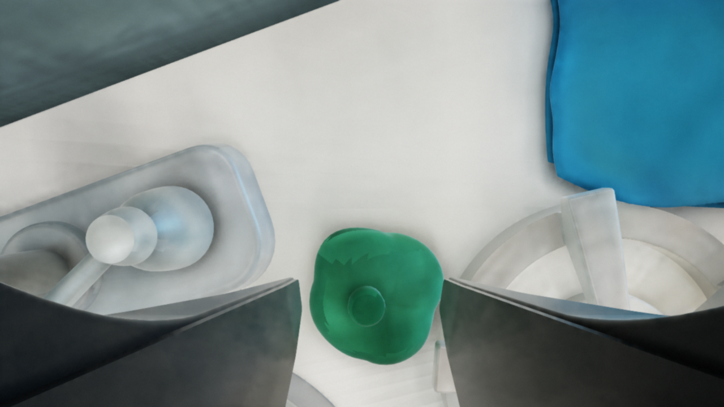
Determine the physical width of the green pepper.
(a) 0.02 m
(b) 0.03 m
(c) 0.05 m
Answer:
(c) 0.05 m
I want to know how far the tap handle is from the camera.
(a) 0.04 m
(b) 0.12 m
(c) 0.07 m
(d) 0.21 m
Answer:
(b) 0.12 m
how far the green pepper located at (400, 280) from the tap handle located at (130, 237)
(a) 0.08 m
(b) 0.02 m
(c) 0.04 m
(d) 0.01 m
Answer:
(a) 0.08 m
